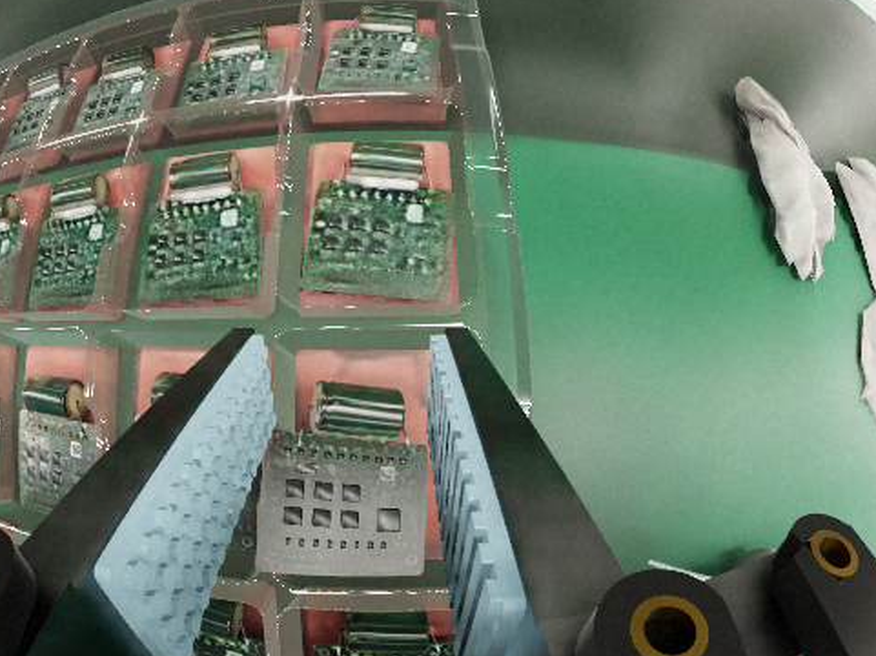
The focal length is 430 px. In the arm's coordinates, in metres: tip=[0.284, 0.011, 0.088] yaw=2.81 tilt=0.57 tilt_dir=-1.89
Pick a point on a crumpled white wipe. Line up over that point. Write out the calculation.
Crumpled white wipe: at (791, 175)
Spot straight below the gripper: (361, 396)
Error right in the image ≈ 0.220 m
Error up in the image ≈ 0.102 m
Image right, in the arm's axes = (cos(yaw), sin(yaw)) = (cos(2.81), sin(2.81)) = (-0.946, 0.326)
Image up, in the arm's axes = (-sin(yaw), cos(yaw)) = (-0.326, -0.946)
Move = error right × image right + error up × image up = 0.220 × (-0.946, 0.326) + 0.102 × (-0.326, -0.946) = (-0.241, -0.025) m
Target = tip + move = (0.284, 0.011) + (-0.241, -0.025) = (0.043, -0.014) m
Length of the move = √((-0.241)² + (-0.025)²) = 0.242 m
Already lined up (within 0.02 m)? 0.242 ≥ 0.02, so no
